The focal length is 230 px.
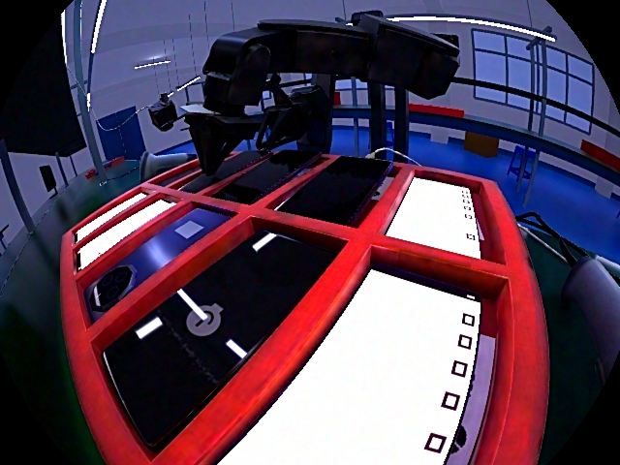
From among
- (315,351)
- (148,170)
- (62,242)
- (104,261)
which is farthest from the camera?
(148,170)

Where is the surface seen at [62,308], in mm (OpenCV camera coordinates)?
(-216, 66, 106)

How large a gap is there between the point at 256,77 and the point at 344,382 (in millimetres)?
299

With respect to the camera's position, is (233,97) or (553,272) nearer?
(553,272)

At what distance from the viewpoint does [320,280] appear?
0.403 ft

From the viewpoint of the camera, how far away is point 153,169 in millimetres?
460

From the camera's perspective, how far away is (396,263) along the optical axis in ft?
0.459

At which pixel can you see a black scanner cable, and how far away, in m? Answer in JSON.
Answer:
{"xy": [562, 245], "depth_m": 0.123}

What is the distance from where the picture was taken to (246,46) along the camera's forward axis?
0.618 feet

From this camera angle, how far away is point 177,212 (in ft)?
0.775

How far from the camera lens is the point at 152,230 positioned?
0.696ft

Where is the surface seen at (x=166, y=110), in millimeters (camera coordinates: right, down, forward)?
(-152, -128, 184)

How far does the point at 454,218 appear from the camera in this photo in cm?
17.3

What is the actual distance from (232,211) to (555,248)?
368 millimetres

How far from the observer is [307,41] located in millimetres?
223

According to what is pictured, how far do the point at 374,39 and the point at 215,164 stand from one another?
29.1 centimetres

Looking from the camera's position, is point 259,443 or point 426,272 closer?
point 259,443

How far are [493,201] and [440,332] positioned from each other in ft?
0.558
